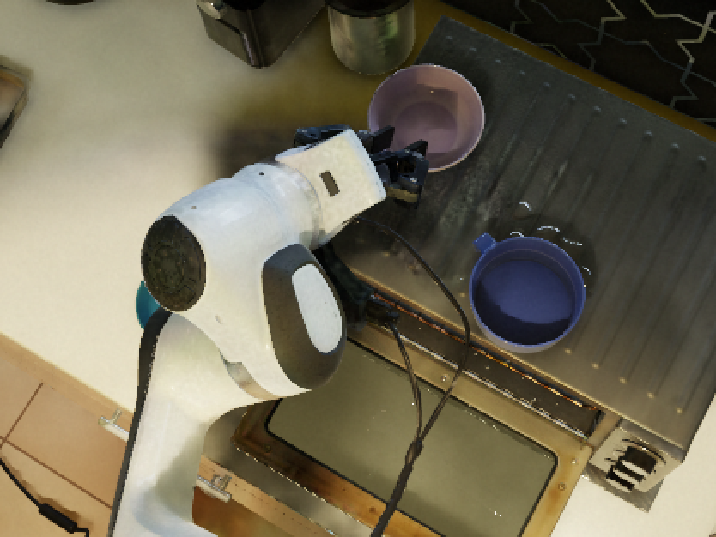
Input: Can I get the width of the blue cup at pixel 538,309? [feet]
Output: 0.4 ft
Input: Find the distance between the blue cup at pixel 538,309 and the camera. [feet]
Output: 4.0 ft
